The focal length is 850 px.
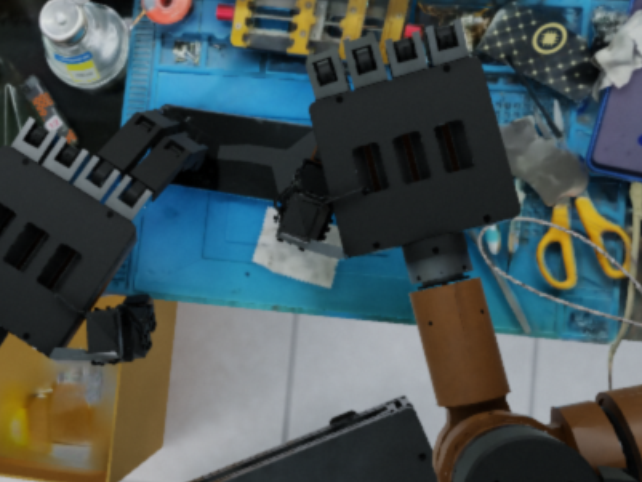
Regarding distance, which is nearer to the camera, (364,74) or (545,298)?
(364,74)

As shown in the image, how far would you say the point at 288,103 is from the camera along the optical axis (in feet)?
2.56

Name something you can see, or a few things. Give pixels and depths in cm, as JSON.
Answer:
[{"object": "orange-red spool", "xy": [167, 2], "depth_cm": 78.0}, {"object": "alcohol dispenser bottle", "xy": [95, 50], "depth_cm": 73.5}]

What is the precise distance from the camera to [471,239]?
0.77 m

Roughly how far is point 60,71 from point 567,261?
0.48 m

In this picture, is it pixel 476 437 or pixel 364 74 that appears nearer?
pixel 476 437

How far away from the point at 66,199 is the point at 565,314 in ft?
1.42

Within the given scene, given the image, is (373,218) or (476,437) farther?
(373,218)

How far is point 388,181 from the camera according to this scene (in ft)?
2.03

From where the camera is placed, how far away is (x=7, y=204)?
0.62m

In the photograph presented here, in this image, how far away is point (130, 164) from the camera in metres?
0.65

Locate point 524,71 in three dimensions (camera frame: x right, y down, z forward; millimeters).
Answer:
(174, -148, 767)

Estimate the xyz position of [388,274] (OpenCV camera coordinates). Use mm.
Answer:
(58, 30, 767)

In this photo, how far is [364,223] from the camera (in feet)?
2.04

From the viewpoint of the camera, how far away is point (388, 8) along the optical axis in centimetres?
75.9

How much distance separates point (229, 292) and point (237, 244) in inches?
1.75

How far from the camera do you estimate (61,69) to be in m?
0.76

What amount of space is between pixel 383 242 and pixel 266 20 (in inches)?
10.94
